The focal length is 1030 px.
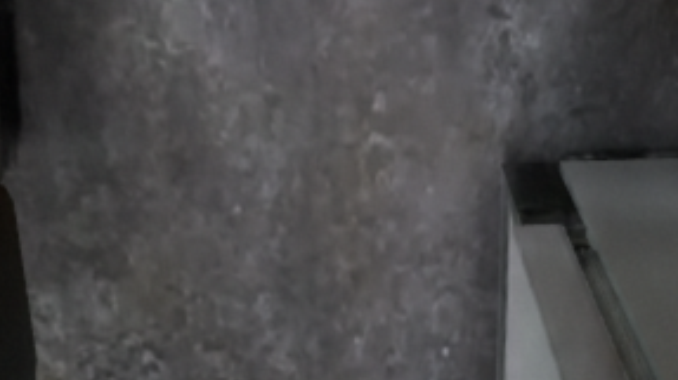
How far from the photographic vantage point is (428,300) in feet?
3.137

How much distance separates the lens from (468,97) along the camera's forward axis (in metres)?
0.872

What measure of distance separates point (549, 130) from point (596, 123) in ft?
0.135

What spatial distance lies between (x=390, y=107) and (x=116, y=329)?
0.332m

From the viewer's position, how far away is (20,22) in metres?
0.855

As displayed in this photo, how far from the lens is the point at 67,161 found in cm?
90.6

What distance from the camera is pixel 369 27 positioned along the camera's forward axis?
0.848 m

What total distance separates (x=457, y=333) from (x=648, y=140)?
0.253 m

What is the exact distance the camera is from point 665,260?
71.1cm

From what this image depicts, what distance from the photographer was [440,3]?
838mm

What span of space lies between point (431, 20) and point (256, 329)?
0.334 meters

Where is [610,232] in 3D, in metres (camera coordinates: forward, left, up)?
(0.753, -0.200, -0.031)

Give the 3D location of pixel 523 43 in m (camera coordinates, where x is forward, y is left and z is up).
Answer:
(0.850, -0.154, 0.122)

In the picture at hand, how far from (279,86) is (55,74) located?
0.610ft

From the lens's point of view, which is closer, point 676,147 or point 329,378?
point 676,147

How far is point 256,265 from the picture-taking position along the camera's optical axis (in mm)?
945

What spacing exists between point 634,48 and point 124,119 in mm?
435

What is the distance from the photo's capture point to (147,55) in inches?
34.01

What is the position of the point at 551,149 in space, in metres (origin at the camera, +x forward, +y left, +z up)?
(0.890, -0.185, 0.035)
